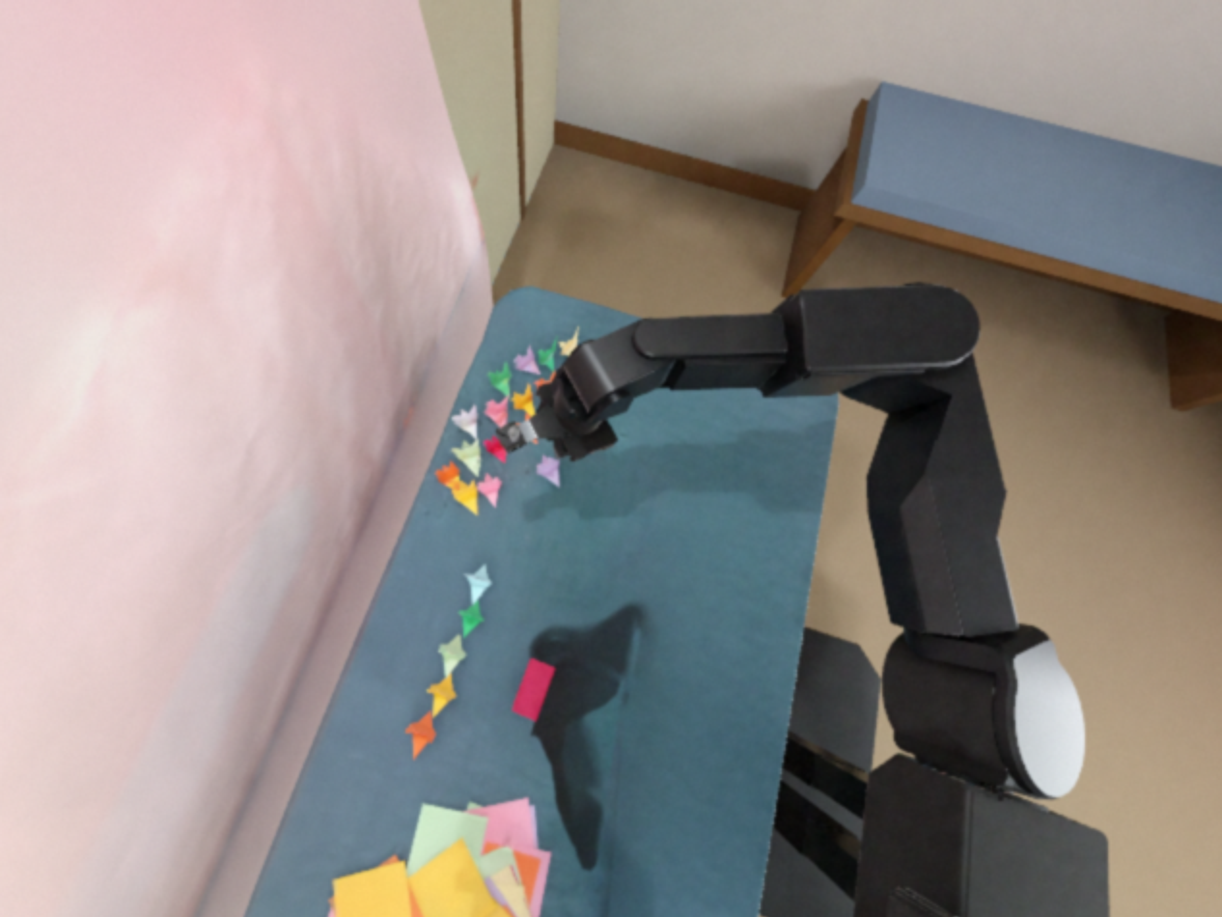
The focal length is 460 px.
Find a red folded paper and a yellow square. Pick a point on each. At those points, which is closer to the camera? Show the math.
Red folded paper: pixel (539, 670), depth ≈ 62.9 cm
Yellow square: pixel (458, 887), depth ≈ 55.7 cm
Compare the depths: 55.7 < 62.9
Closer: yellow square
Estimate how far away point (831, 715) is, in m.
1.08
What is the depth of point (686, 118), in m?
1.63
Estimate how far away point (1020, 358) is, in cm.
163.9
